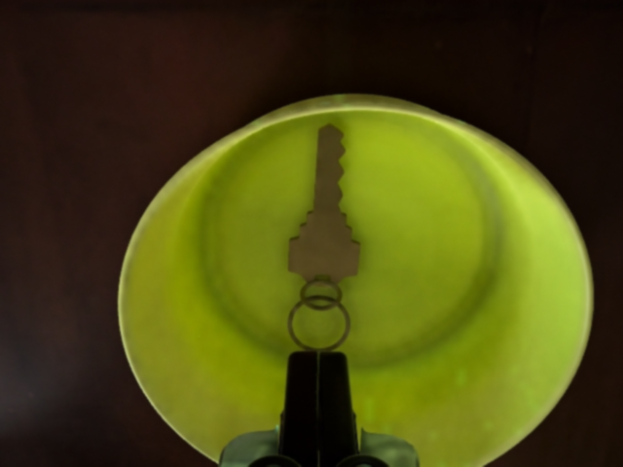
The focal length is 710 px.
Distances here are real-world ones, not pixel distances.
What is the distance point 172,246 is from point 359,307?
66 mm

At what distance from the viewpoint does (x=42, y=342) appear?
9.66 inches

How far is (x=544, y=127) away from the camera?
0.674 ft

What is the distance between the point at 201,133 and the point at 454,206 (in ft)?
0.256

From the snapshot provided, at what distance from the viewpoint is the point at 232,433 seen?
0.211m

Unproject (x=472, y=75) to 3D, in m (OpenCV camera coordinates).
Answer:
(0.045, -0.044, 0.199)

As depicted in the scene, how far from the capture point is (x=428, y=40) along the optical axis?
0.195 m

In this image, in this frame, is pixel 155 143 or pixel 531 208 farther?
pixel 155 143

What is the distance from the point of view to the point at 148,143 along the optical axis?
21.1 cm

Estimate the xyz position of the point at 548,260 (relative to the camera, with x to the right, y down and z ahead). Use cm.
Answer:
(6.3, 0.7, 18.9)

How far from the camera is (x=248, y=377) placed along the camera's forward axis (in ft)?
0.745

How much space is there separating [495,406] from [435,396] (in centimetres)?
2.2

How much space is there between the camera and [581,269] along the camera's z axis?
173 millimetres

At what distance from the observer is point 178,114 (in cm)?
20.6

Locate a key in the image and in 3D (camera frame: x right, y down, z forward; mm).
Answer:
(328,231), at (5, -1, 216)

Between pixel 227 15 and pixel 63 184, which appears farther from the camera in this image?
pixel 63 184

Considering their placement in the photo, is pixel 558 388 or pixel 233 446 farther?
pixel 558 388

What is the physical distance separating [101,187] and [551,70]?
136mm
